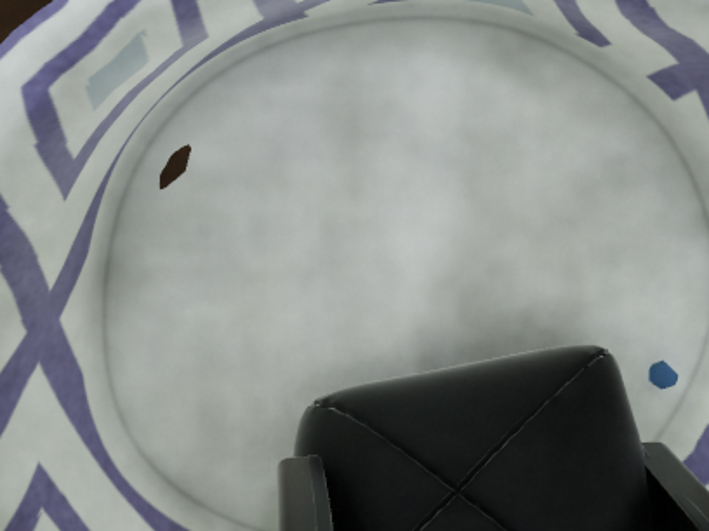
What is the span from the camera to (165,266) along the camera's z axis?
17.5 cm

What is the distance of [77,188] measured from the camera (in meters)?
0.16

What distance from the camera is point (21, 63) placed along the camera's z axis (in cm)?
12.8

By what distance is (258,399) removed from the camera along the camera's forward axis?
18.4 centimetres

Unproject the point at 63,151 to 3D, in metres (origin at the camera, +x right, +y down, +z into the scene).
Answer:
(-0.037, -0.015, 0.143)

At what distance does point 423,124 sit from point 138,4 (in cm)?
5.6

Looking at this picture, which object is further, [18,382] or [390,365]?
[390,365]

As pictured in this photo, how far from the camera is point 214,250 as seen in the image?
0.574ft

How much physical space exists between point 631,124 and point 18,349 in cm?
9.6

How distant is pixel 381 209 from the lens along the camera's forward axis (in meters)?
0.17

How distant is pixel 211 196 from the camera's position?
0.17 meters

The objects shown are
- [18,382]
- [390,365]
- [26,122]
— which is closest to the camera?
[26,122]

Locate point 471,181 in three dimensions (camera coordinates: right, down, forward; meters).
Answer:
(0.018, -0.013, 0.174)

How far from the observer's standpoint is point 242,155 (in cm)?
17.1

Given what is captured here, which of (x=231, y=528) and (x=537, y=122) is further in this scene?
(x=231, y=528)

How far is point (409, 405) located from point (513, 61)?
5.3 cm

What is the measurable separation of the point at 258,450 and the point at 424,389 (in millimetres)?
40

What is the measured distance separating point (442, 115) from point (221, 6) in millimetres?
45

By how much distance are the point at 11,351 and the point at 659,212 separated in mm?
100

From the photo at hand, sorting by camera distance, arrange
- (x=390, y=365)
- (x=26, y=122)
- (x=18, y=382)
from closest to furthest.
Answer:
(x=26, y=122) < (x=18, y=382) < (x=390, y=365)

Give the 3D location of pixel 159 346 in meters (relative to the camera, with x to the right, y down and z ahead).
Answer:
(-0.031, 0.013, 0.178)

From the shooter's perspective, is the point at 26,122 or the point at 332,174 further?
the point at 332,174

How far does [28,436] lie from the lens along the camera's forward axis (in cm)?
16.0
